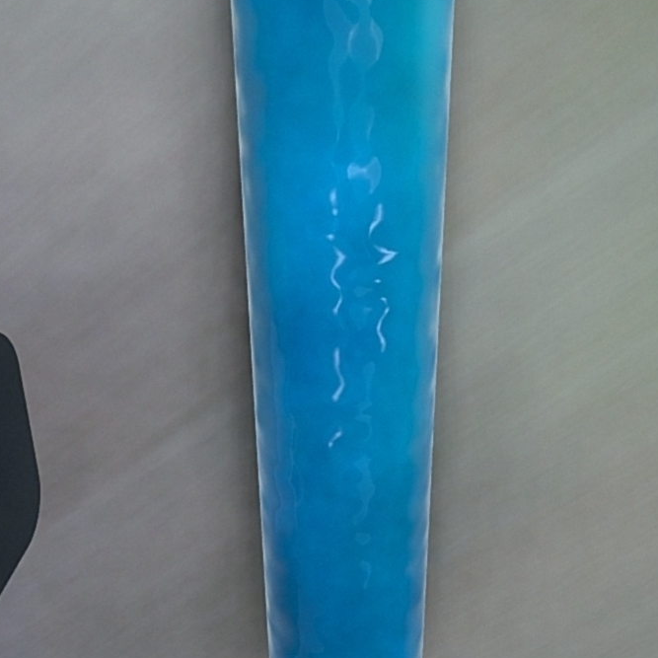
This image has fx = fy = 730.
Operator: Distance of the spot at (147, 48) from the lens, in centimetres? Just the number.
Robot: 18
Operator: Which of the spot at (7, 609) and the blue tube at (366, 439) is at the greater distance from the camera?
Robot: spot at (7, 609)
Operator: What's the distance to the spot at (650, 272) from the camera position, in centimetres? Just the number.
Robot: 20
